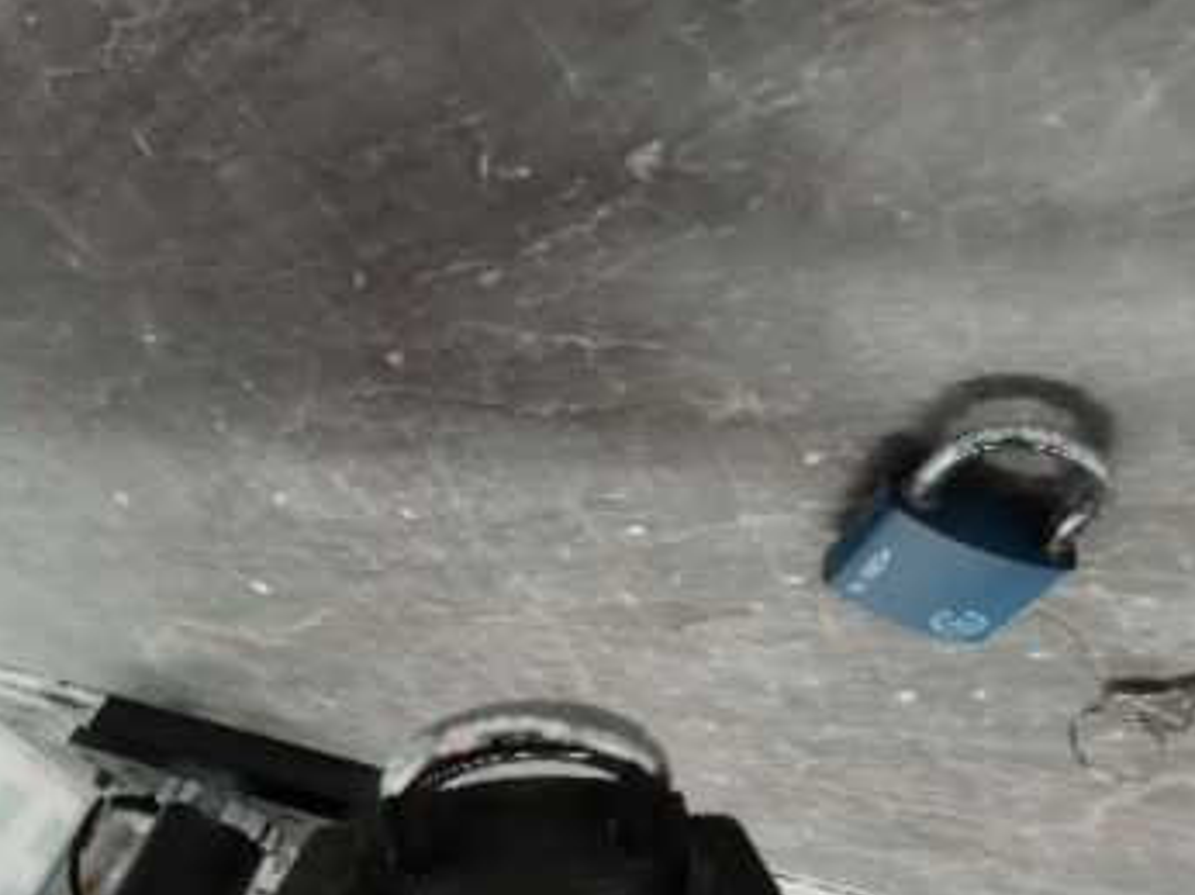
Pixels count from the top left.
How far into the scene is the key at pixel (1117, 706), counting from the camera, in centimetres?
approximately 21.1cm

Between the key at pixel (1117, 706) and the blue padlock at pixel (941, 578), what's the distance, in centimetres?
approximately 7.4cm

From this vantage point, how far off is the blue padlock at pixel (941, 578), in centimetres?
approximately 18.1cm

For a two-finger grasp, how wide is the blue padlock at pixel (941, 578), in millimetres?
approximately 35mm

